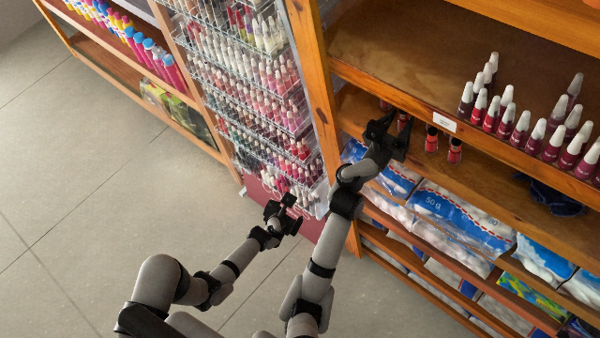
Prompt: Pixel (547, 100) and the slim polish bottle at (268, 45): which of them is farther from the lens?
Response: The slim polish bottle at (268, 45).

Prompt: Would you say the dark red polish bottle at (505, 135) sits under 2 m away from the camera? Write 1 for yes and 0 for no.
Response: 1

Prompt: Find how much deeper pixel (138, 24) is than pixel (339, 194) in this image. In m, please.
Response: The gap is 1.246 m.

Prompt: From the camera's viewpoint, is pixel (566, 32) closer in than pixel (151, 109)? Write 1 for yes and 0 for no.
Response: 1

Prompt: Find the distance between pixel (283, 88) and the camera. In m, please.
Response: Pixel (283, 88) sits about 1.243 m away.

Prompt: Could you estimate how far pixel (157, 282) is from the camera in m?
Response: Roughly 0.970 m from the viewpoint.

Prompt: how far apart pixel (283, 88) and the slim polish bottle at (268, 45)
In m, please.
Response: That's roughly 0.150 m.

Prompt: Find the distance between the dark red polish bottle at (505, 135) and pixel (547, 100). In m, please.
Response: Close to 0.124 m.

